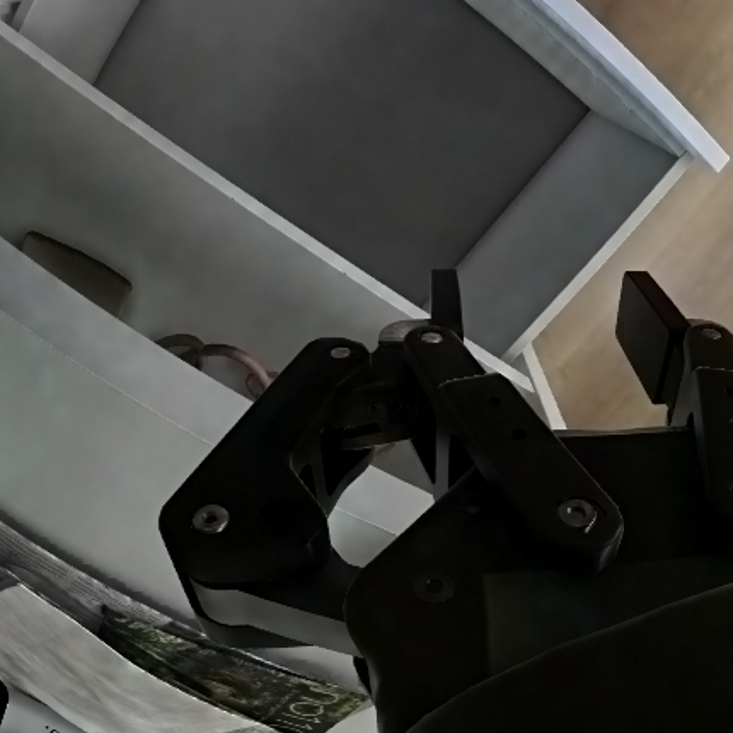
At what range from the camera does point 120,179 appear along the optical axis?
0.362 m

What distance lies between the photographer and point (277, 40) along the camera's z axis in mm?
541

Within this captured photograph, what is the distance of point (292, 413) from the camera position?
10.0 centimetres

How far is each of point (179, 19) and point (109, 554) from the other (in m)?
0.528

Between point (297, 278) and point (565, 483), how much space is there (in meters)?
0.340

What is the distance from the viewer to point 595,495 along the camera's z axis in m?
0.074

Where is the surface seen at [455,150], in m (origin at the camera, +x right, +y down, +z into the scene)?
(0.094, -0.231, 0.602)

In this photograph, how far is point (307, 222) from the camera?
2.145 ft

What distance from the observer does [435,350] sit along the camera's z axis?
0.115 metres

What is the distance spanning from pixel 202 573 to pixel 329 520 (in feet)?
0.511

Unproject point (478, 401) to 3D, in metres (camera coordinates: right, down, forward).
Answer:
(0.018, 0.006, 0.094)

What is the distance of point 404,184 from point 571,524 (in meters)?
0.598

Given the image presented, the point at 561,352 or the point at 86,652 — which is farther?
the point at 561,352

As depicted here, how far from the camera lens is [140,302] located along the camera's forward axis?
41.4 centimetres

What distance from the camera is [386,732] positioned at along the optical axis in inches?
2.22

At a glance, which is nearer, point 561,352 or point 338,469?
point 338,469

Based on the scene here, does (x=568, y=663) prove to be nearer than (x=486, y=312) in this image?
Yes

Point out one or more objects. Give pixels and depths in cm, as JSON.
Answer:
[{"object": "white paper", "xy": [115, 699], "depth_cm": 27.9}]
